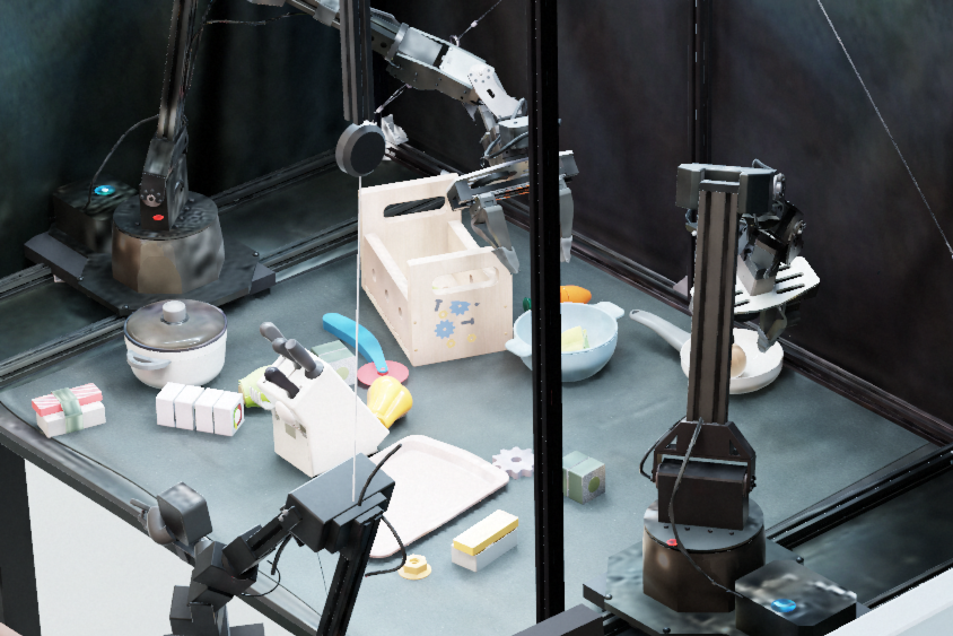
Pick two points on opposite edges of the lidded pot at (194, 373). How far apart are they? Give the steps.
Real size ≈ 11.6 cm
Opposite edges: (127, 363), (224, 358)
Size in the image = √((224 - 127)² + (363 - 358)²) = 97 px
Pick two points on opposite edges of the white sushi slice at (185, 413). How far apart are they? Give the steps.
Real size ≈ 4.9 cm
Opposite edges: (182, 429), (191, 386)
Size in the image = √((191 - 182)² + (429 - 386)²) = 44 px
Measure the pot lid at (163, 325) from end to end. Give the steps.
Real size ≈ 11.8 cm
Opposite edges: (124, 325), (227, 325)
Size in the image = 227 - 124 = 103 px
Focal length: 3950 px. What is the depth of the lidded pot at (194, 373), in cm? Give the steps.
Depth = focal length · real size / size in the image = 3950 · 11.6 / 97 = 472.4 cm
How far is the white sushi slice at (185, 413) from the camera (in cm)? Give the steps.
Depth = focal length · real size / size in the image = 3950 · 4.9 / 44 = 439.9 cm
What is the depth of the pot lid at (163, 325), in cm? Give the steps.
Depth = focal length · real size / size in the image = 3950 · 11.8 / 103 = 452.5 cm
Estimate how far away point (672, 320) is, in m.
4.645
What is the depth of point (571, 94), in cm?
472.0
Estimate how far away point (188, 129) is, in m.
4.843
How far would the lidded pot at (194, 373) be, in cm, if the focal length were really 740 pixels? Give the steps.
Depth = focal length · real size / size in the image = 740 · 11.6 / 97 = 88.5 cm
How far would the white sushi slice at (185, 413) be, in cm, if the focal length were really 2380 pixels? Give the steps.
Depth = focal length · real size / size in the image = 2380 · 4.9 / 44 = 265.0 cm
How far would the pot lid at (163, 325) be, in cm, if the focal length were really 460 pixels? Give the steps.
Depth = focal length · real size / size in the image = 460 · 11.8 / 103 = 52.7 cm
